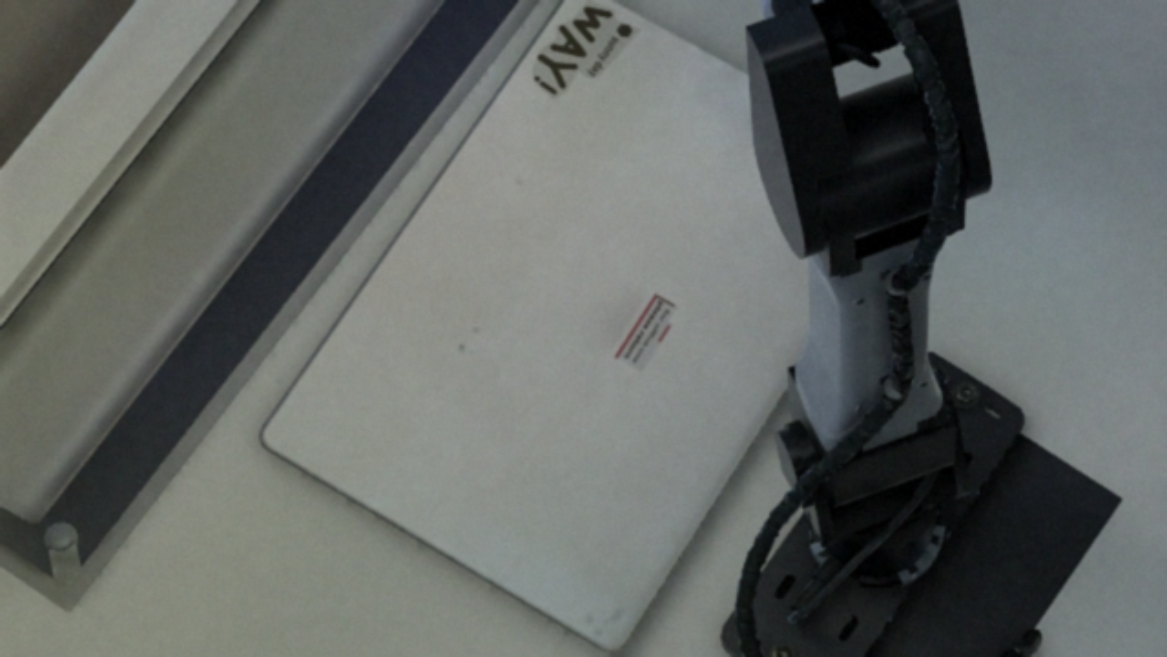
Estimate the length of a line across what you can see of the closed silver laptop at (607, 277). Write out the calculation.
Real size ≈ 32.1 cm
Edge pixels: (434, 551), (739, 69)
Apparent size = √((739 − 434)² + (551 − 69)²) = 570 px
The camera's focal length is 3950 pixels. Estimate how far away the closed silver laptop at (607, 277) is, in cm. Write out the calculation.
Distance = focal length × real size ÷ apparent size = 3950 × 32.1 ÷ 570 = 222.4 cm
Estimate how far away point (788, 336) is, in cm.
212.6
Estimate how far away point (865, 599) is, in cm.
207.9
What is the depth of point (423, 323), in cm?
212.9
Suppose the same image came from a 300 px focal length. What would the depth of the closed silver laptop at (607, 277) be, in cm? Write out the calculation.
Distance = focal length × real size ÷ apparent size = 300 × 32.1 ÷ 570 = 16.9 cm
